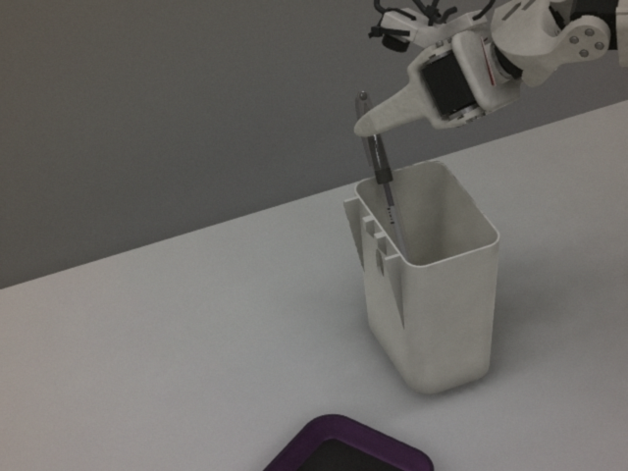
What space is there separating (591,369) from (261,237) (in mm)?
249

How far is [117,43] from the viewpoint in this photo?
1.714m

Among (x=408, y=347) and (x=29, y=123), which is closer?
(x=408, y=347)

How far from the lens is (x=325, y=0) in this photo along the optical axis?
1.779 metres

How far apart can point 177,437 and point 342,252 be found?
194 millimetres

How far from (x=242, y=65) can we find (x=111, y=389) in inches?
27.32

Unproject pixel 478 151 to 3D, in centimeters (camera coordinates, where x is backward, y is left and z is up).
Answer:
(-131.0, -11.7, 6.0)

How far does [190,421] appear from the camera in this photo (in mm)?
1119

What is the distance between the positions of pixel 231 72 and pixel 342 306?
0.635m

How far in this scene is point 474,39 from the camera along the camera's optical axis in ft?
3.450

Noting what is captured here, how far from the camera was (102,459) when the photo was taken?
1.099m

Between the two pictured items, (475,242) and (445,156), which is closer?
(475,242)

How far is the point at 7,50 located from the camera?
1.672m

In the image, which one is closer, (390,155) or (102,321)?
(102,321)

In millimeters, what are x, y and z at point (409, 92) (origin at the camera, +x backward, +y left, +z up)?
(-1060, -55, 82)

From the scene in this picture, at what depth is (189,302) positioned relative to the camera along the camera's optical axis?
47.34 inches

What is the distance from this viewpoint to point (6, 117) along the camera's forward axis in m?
1.714
